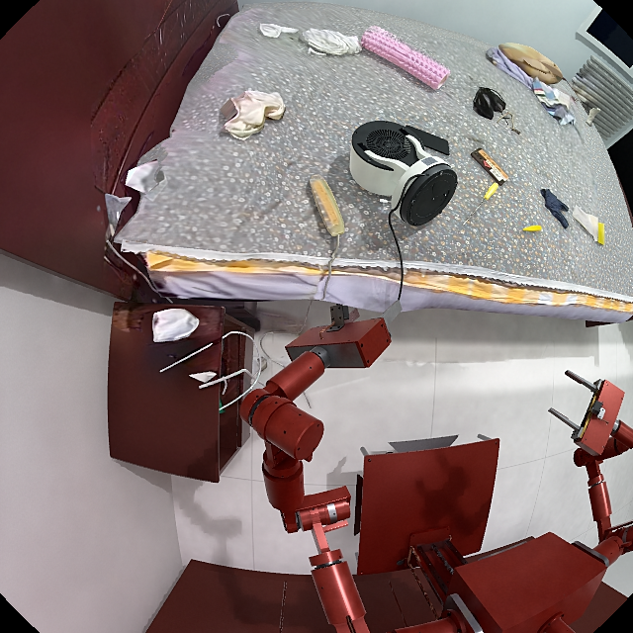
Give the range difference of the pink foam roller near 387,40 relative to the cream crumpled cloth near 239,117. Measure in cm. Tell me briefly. About 12.7 centimeters further away.
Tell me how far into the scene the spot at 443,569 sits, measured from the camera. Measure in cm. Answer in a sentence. The depth is 66.4 centimeters.
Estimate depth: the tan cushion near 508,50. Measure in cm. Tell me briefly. Approximately 81.9 centimeters.
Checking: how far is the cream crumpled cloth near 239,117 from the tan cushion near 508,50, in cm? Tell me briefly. Estimated: 152.3 centimeters.
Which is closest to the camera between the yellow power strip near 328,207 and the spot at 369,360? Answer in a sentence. The spot at 369,360 is the nearer one.
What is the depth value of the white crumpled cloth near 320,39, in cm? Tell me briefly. Depth: 79.9 centimeters.
